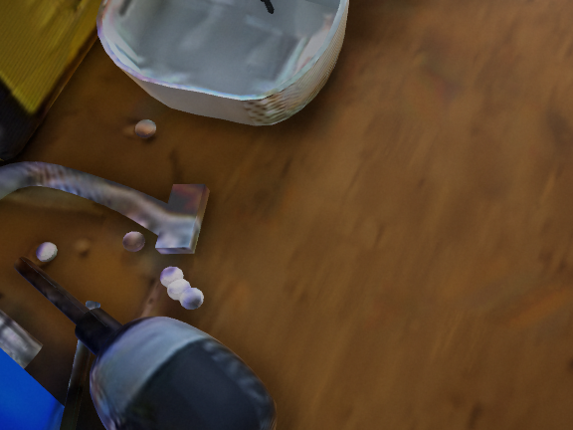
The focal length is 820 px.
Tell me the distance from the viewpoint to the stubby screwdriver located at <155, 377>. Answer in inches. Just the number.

8.1

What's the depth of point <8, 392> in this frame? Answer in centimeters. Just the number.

20.1

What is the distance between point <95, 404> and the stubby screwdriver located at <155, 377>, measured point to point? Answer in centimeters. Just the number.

2.3

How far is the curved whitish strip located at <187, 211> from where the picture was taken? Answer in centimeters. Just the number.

25.7

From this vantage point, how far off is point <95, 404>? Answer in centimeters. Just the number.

21.7

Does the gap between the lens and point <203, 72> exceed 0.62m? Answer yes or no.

no

